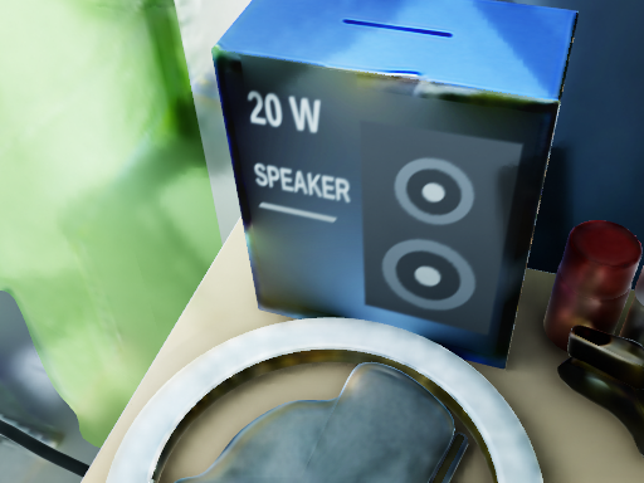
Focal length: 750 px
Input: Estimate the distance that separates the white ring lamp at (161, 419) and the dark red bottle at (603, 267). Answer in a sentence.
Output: The estimated distance from the dark red bottle at (603, 267) to the white ring lamp at (161, 419) is 11.2 inches.
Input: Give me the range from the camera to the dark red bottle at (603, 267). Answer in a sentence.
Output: The dark red bottle at (603, 267) sits 17.9 inches from the camera.
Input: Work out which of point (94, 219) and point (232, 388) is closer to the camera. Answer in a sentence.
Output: In the depth comparison of point (94, 219) and point (232, 388), the closer one is point (232, 388).
